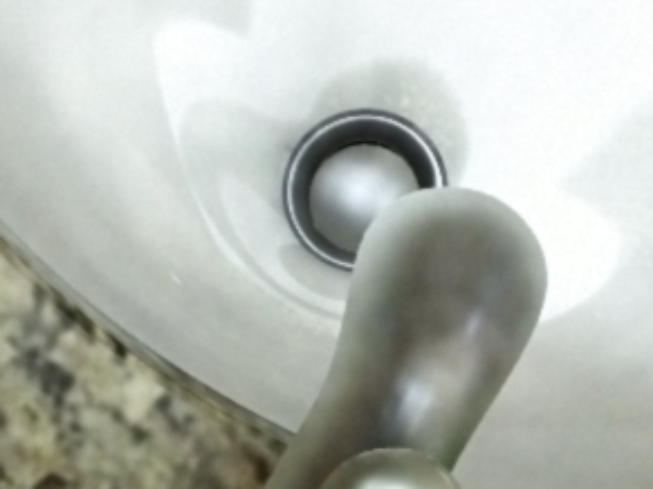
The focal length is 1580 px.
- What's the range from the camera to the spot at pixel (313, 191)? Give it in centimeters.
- 53.5 centimeters
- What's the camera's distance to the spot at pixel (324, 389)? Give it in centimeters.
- 32.3 centimeters
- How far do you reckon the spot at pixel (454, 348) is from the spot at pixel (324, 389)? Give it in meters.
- 0.030 meters
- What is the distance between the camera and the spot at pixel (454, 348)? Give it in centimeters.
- 30.9 centimeters
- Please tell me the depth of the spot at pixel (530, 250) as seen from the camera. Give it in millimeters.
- 325 millimeters
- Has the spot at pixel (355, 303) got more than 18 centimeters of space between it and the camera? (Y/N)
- Y
